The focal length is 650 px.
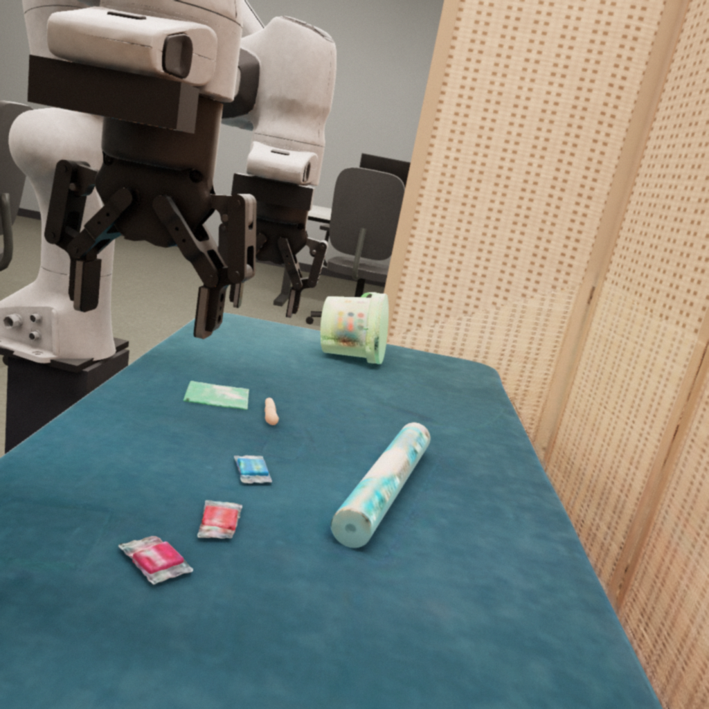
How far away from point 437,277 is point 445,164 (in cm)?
26.2

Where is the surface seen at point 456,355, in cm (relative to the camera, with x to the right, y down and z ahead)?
(25.3, 0.3, 159.8)

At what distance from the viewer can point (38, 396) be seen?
3.520 ft

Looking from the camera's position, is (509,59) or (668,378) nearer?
(668,378)

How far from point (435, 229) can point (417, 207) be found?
6.6 cm

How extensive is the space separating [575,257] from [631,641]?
81.8cm

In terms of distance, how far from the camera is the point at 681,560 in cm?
97.8

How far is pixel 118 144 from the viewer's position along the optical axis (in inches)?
16.02

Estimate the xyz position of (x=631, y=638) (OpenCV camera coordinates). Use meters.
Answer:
(0.464, 0.474, 1.080)

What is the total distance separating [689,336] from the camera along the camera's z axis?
1.08m

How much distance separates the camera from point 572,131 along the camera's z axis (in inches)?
56.15

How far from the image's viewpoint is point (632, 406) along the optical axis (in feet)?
4.03

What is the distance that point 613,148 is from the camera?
1.42 m

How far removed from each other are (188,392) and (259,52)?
52.0cm

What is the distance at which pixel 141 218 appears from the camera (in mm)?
442

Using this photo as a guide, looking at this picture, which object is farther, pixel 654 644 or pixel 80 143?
pixel 654 644

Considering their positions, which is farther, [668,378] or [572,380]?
[572,380]
